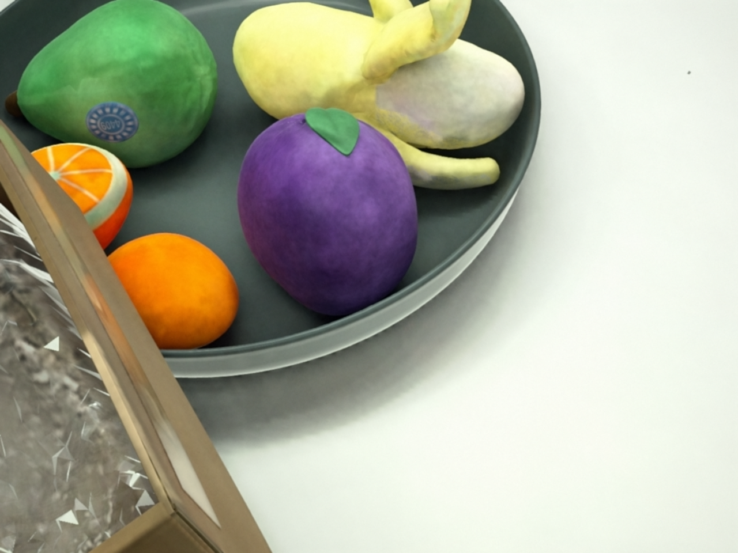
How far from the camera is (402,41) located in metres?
0.941

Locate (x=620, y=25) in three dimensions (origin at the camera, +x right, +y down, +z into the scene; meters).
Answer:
(0.106, -0.106, 1.047)

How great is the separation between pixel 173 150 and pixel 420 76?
0.109 metres

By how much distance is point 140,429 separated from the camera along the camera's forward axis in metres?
0.729

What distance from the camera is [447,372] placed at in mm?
926

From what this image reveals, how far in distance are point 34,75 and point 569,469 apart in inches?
11.01

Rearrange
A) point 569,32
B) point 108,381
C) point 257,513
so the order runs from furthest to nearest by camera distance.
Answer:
point 569,32, point 257,513, point 108,381

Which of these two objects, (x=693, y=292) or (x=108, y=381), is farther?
(x=693, y=292)

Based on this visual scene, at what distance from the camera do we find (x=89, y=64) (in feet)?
3.217

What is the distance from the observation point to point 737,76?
1.017 meters

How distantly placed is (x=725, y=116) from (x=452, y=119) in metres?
0.120

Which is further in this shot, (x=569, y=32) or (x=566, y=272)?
(x=569, y=32)

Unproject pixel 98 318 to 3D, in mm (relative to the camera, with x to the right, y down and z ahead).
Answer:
(-85, 13, 785)

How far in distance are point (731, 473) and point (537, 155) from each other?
179 mm

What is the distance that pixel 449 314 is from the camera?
3.102 ft

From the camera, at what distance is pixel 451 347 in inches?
36.78

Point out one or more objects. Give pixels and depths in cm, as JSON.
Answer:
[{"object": "green plush pear", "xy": [141, 56], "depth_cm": 97.7}, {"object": "brown cardboard box", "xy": [145, 386], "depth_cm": 78.0}, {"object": "purple plush plum", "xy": [330, 228], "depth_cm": 89.9}]

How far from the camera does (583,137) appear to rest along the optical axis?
1003 mm
